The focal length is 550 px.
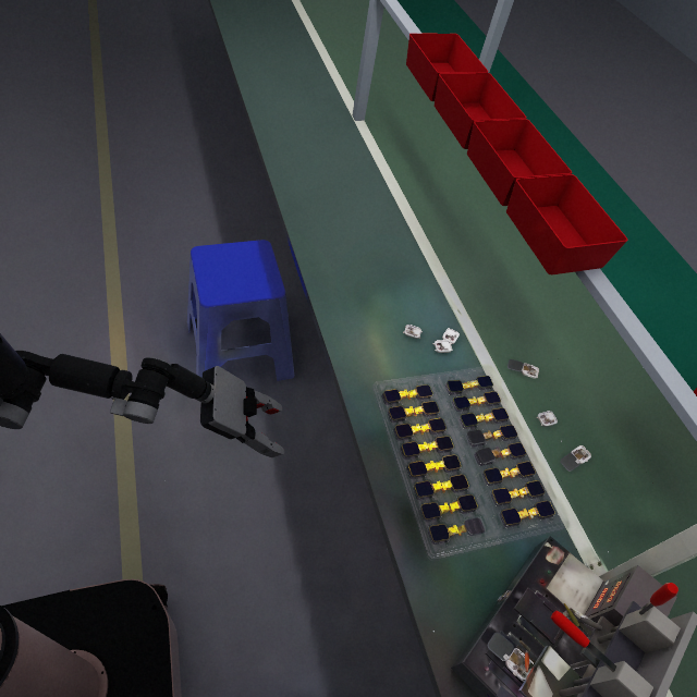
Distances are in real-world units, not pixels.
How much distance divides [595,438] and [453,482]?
42.1cm

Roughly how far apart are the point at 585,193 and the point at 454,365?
0.55 meters

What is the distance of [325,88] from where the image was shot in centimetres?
223.6

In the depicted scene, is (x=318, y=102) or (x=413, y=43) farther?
(x=318, y=102)

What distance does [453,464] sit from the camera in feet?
4.17

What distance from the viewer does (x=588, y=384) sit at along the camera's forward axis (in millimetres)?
1490

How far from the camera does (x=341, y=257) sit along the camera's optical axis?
1655 millimetres

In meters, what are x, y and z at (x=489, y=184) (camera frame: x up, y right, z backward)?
(0.352, 0.303, -1.174)

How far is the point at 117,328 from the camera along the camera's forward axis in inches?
90.26

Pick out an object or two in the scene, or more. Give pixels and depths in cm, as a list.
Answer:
- clear plastic tray [479, 524]: 119.8 cm
- white rail [581, 538]: 121.9 cm
- blue stool [212, 296]: 186.4 cm
- red parts bins [497, 146]: 125.5 cm
- grey test fixture [558, 613]: 78.3 cm

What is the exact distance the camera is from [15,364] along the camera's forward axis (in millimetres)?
948

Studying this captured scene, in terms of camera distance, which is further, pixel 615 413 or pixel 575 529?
pixel 615 413

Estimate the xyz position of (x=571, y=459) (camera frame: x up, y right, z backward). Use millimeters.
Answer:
(-269, 542, -1329)

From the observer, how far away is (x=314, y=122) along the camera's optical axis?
6.810ft

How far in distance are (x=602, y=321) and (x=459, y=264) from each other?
46.3 cm

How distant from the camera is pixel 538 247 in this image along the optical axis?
41.23 inches

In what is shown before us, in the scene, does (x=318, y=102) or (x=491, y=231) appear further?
(x=318, y=102)

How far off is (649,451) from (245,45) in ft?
7.25
